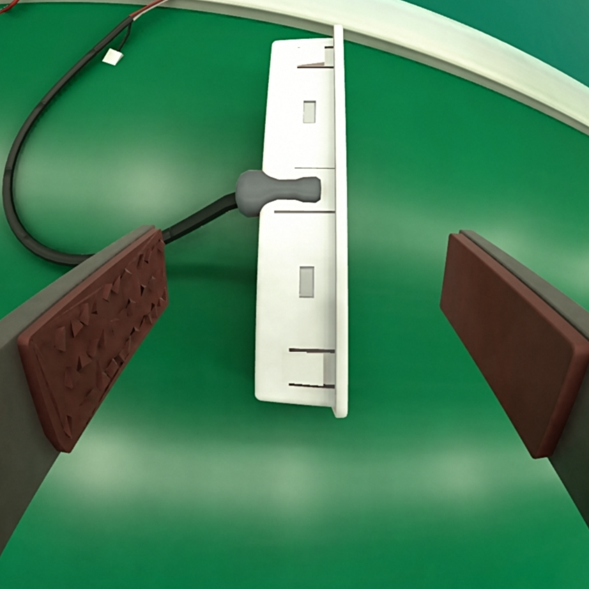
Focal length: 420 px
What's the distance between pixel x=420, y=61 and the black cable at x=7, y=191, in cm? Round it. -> Around 23 centimetres
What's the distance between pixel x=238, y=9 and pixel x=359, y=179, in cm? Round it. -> Around 12 centimetres
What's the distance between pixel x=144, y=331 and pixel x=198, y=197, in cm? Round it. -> Around 10 centimetres
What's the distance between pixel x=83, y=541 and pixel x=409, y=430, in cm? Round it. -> Around 15 centimetres
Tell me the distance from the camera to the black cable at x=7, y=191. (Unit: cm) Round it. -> Around 15 centimetres
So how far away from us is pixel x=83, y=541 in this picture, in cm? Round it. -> Around 14 centimetres
